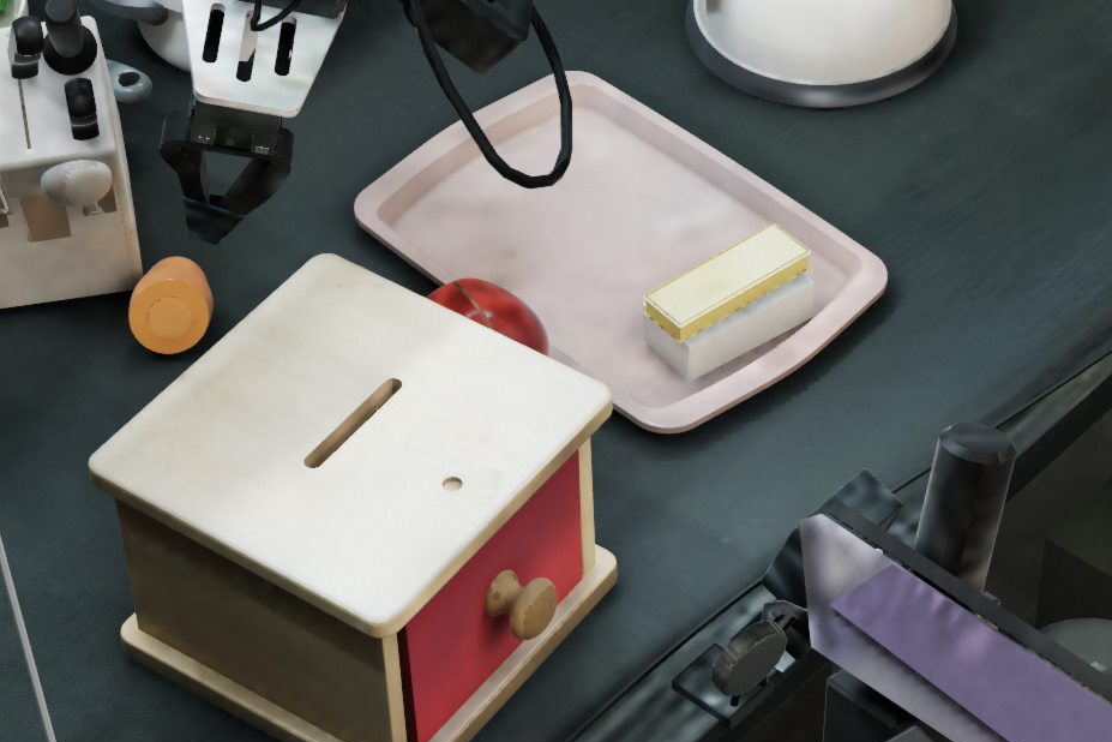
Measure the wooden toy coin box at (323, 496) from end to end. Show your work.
Actual span: about 19.5 cm
Endpoints: (151, 401), (569, 633)
Span in pixels = sqrt((569 - 151)^2 + (633 - 401)^2) = 478 px
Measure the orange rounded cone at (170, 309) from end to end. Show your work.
Actual span: about 4.6 cm
Endpoints: (150, 350), (194, 261)
Span in pixels = sqrt((194 - 150)^2 + (350 - 261)^2) = 99 px
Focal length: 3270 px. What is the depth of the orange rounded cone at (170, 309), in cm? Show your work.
Distance = focal length * actual span / span in pixels = 3270 * 4.6 / 99 = 151.9 cm
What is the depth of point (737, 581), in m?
1.356
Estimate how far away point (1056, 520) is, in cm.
240.8
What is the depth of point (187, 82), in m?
1.601
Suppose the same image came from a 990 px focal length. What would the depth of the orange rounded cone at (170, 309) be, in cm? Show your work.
Distance = focal length * actual span / span in pixels = 990 * 4.6 / 99 = 46.0 cm
